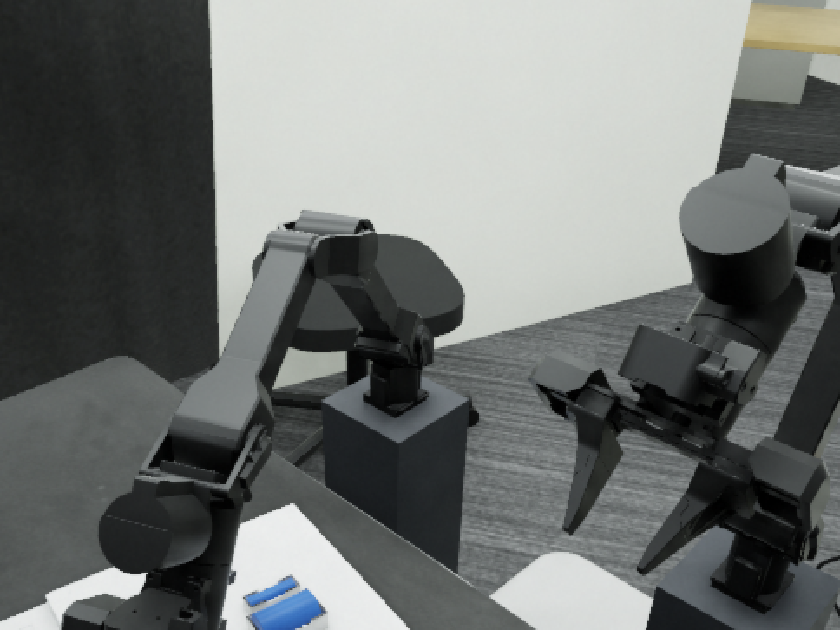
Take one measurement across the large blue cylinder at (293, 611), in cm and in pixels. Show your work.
Actual size ≈ 6.0 cm
Opposite edges: (258, 628), (317, 601)
Apparent size = √((317 - 258)² + (628 - 601)²) = 65 px
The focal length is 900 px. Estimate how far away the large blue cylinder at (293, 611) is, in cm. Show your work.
Depth = focal length · actual size / apparent size = 900 · 6.0 / 65 = 83.1 cm
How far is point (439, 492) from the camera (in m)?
1.243
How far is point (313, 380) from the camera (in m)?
2.629
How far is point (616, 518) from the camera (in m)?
2.150
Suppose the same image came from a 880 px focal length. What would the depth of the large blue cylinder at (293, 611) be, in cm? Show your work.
Depth = focal length · actual size / apparent size = 880 · 6.0 / 65 = 81.2 cm
